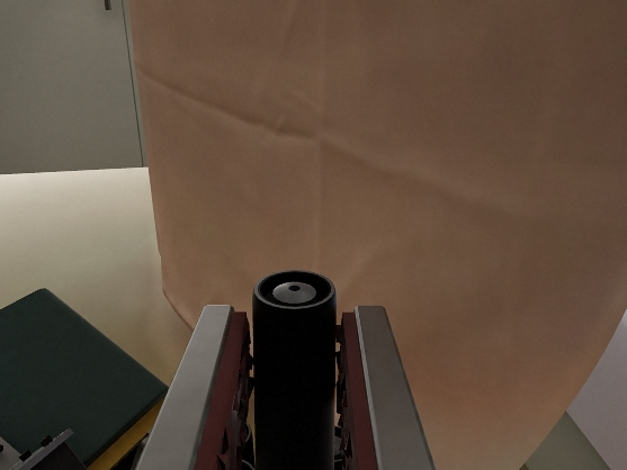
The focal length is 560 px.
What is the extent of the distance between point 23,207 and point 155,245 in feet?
0.772

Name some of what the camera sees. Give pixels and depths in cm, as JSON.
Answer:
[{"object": "black cylinder", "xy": [298, 460], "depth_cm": 9.8}]

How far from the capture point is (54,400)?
21.0 cm

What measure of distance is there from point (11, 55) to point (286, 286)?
78.65 inches

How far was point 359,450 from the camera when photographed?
6.5 centimetres

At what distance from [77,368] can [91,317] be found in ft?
0.895

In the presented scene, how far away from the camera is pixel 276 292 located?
0.303ft

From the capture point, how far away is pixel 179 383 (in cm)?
7.6

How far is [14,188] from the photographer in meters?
0.794

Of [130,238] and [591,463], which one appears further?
[591,463]

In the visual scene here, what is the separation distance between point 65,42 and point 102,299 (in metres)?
1.539

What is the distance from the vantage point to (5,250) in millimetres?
604

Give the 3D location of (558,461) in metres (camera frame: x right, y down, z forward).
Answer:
(0.494, 0.457, 1.143)

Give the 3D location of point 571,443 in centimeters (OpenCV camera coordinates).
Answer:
(49.7, 40.2, 109.4)

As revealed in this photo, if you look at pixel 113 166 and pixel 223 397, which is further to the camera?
pixel 113 166

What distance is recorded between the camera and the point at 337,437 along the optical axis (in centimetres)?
15.0

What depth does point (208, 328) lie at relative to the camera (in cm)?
8.9

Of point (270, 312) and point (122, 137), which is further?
point (122, 137)
